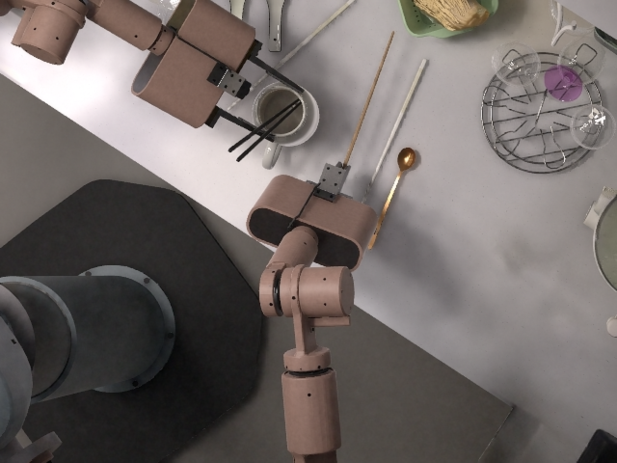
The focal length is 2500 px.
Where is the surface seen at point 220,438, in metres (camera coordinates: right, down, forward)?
(-0.147, 0.345, 4.160)

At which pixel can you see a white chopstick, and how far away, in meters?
[418, 74], 3.309 meters

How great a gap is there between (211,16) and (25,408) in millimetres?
606

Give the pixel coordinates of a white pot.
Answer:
(607,197)

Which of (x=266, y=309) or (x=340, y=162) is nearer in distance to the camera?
(x=266, y=309)

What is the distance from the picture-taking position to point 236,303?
4124mm

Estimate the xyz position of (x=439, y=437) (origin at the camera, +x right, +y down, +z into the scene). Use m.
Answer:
(0.216, 0.340, 4.124)

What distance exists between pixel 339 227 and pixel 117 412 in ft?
3.71

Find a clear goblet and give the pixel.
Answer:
(515, 57)

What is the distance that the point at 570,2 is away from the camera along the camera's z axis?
8.099 feet

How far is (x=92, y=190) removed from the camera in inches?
163.42

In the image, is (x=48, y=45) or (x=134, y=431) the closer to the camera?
(x=48, y=45)

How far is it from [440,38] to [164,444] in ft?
3.74

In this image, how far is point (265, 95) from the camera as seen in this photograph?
10.599ft

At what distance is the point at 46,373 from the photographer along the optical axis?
3269 millimetres

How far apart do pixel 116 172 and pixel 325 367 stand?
1.28m

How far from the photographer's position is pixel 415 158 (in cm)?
330.3

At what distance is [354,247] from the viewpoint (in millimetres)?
3103

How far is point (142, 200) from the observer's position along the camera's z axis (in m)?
4.14

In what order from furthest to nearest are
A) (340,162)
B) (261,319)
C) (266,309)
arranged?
(261,319), (340,162), (266,309)
